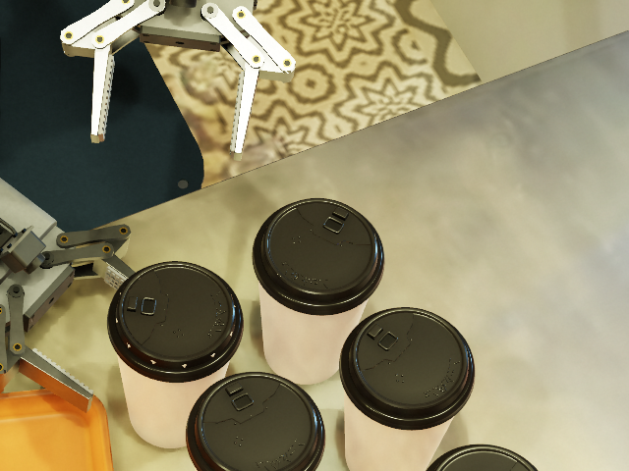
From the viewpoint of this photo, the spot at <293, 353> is 5.2 feet away.
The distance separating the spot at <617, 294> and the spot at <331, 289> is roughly 0.9 feet.
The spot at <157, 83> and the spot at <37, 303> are 2.9 feet apart.
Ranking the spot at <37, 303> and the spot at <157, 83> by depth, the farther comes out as the spot at <157, 83>.
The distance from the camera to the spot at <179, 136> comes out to 7.9 feet.
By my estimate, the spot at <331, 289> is 5.0 feet from the camera.
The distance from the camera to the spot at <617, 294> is 5.6 feet.
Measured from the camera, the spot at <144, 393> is 5.0 feet away.
